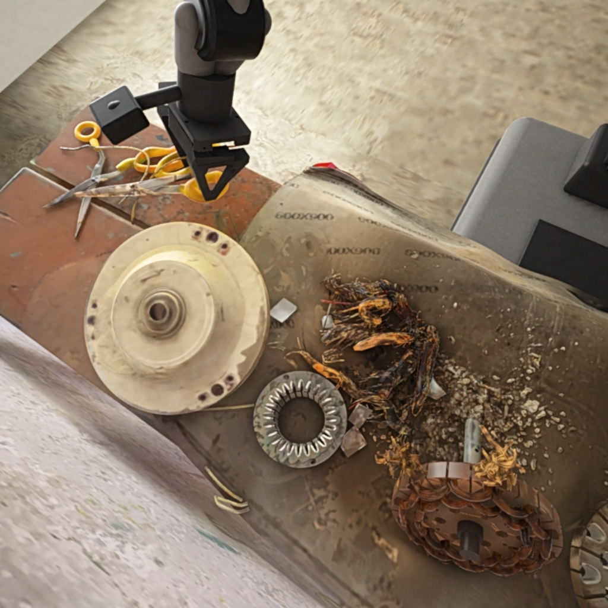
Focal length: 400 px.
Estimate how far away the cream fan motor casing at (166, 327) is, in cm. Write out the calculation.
Actual size ≈ 20.2 cm
Edges: (107, 387), (244, 250)
Apparent size = √((244 − 107)² + (387 − 250)²) = 194 px
Distance from the camera = focal length × actual size / apparent size = 400 × 20.2 / 194 = 41.6 cm
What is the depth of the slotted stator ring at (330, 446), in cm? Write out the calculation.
Actual size ≈ 9.2 cm
Edges: (300, 371), (300, 467)
Apparent size = 467 − 371 = 96 px
Distance from the camera = focal length × actual size / apparent size = 400 × 9.2 / 96 = 38.3 cm
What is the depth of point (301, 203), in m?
0.53
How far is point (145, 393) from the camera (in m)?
0.41
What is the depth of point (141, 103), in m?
0.38
